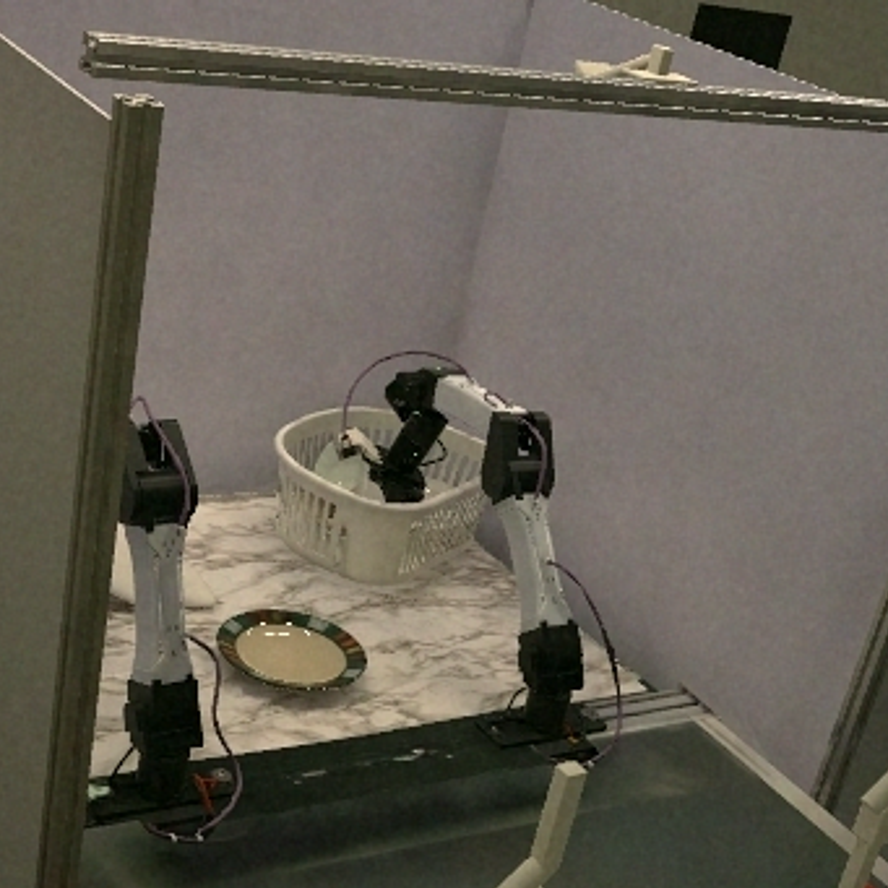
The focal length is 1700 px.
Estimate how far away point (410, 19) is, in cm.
276.0
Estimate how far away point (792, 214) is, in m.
2.436
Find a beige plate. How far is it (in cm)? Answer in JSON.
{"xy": [274, 654], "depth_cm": 247.3}
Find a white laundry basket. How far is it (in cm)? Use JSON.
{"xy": [365, 555], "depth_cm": 272.7}
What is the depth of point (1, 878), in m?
1.752
